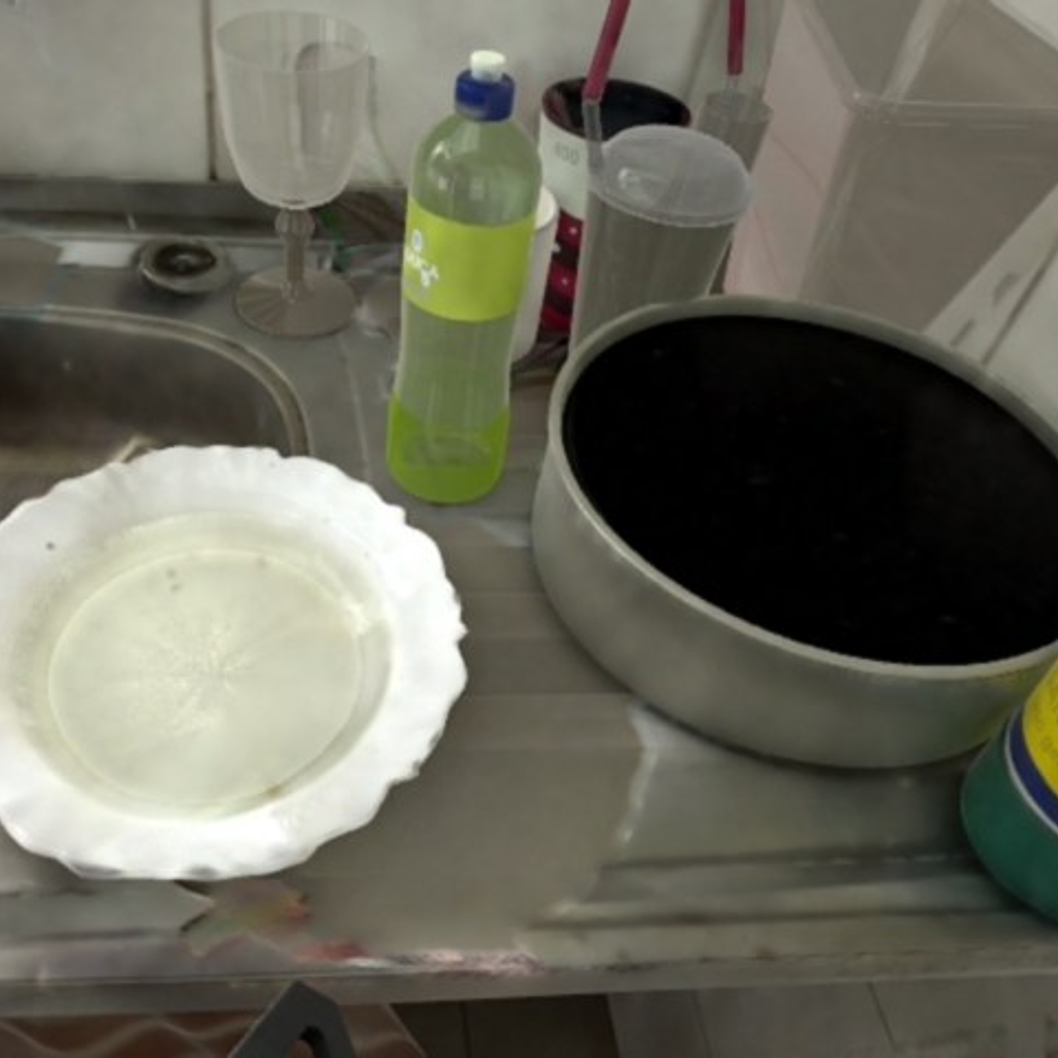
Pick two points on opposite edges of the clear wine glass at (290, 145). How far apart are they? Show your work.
True span ~ 18.7 cm
Edges: (290, 11), (290, 337)
Apparent span = 337 - 11 = 326 px
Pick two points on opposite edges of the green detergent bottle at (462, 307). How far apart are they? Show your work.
True span ~ 5.7 cm
Edges: (401, 301), (520, 314)
Apparent span = sqrt((520 - 401)**2 + (314 - 301)**2) = 120 px
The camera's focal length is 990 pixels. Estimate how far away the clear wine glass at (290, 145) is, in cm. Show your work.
Depth = focal length * true span / apparent span = 990 * 18.7 / 326 = 56.8 cm
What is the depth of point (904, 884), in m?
0.397
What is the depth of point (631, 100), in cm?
62.0
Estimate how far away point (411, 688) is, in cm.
41.5
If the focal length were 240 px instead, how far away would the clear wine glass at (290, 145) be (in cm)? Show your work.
Depth = focal length * true span / apparent span = 240 * 18.7 / 326 = 13.8 cm
